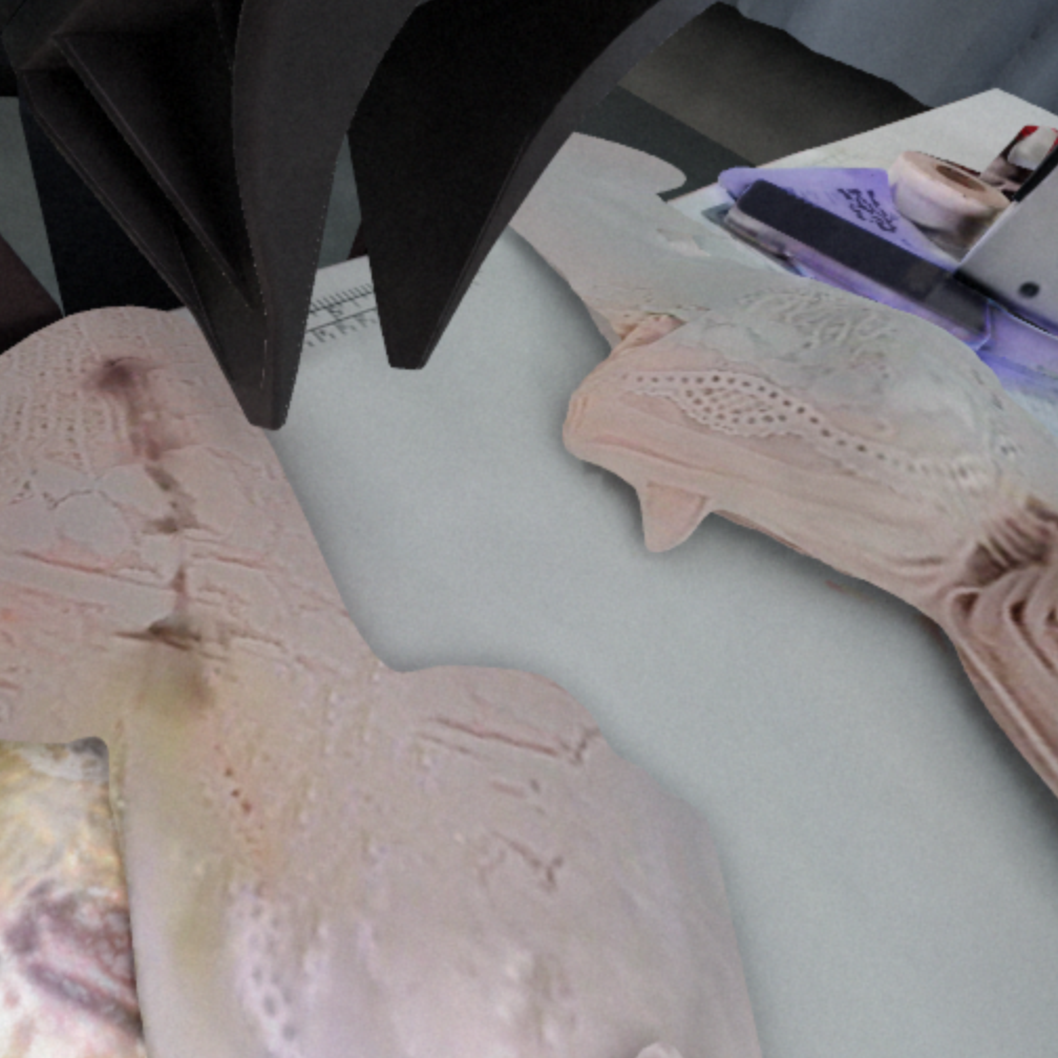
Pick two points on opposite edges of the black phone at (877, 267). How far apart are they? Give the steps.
Actual span ≈ 16.1 cm
Opposite edges: (739, 197), (988, 324)
Span in pixels = √((988 - 739)² + (324 - 197)²) = 280 px
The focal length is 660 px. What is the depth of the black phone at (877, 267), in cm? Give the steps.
Depth = focal length · actual span / span in pixels = 660 · 16.1 / 280 = 38.0 cm
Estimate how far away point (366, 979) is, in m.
0.12
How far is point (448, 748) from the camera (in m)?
0.15
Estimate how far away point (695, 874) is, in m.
0.15
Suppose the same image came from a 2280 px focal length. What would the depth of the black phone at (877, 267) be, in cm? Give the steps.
Depth = focal length · actual span / span in pixels = 2280 · 16.1 / 280 = 131.1 cm
